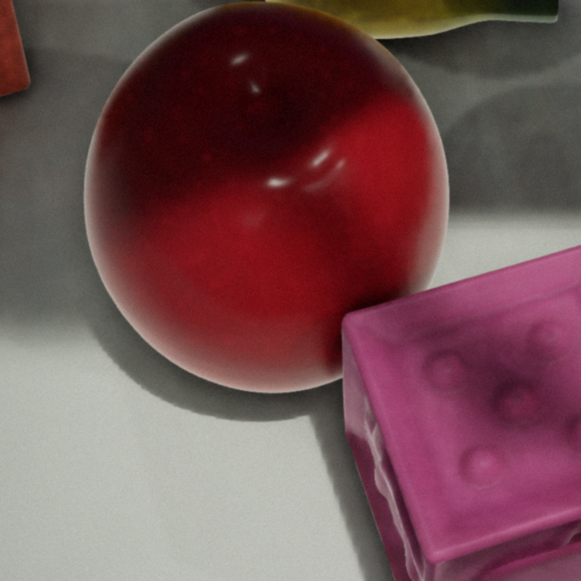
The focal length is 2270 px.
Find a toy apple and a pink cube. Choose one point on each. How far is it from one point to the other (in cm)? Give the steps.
Toy apple: pixel (222, 142), depth: about 42.8 cm
Pink cube: pixel (578, 430), depth: about 42.1 cm
Difference across the image: about 8.6 cm
Depth difference = 42.8 - 42.1 = 0.7 cm
Distance = sqrt(difference across the image^2 + depth difference^2) = sqrt(8.6^2 + 0.7^2) = 8.6 cm
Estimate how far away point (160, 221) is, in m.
0.431
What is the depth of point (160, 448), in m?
0.475
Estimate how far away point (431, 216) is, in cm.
44.9
